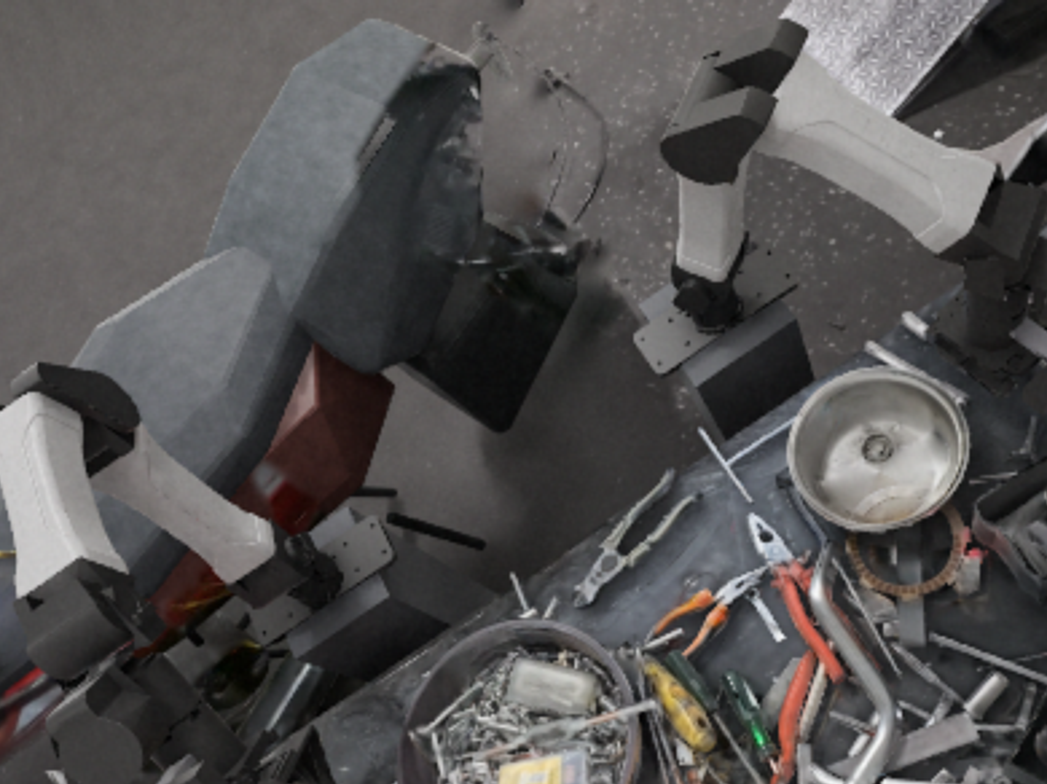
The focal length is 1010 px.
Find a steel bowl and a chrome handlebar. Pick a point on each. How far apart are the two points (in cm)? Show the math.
Steel bowl: at (889, 401), depth ~ 105.9 cm
Chrome handlebar: at (822, 592), depth ~ 101.0 cm
Gap in the image plane ~ 21.1 cm
Depth gap = 105.9 - 101.0 = 4.9 cm
Total distance = sqrt(gap in the image plane**2 + depth gap**2) = sqrt(21.1**2 + 4.9**2) = 21.7 cm
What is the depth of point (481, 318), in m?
1.720
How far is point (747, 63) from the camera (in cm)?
78.5
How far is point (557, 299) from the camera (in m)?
1.896
